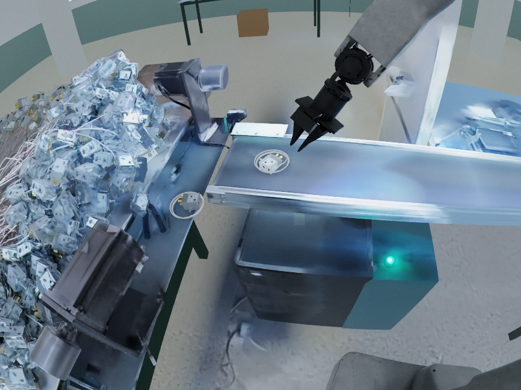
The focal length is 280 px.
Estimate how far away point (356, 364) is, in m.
0.770
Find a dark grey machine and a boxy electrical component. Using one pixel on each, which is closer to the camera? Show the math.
Dark grey machine: pixel (97, 281), depth ≈ 32.1 cm
Boxy electrical component: pixel (272, 165), depth ≈ 66.7 cm
Comparison: 32.1 < 66.7
Answer: dark grey machine
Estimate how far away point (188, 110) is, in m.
0.844
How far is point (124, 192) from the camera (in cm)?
58.4
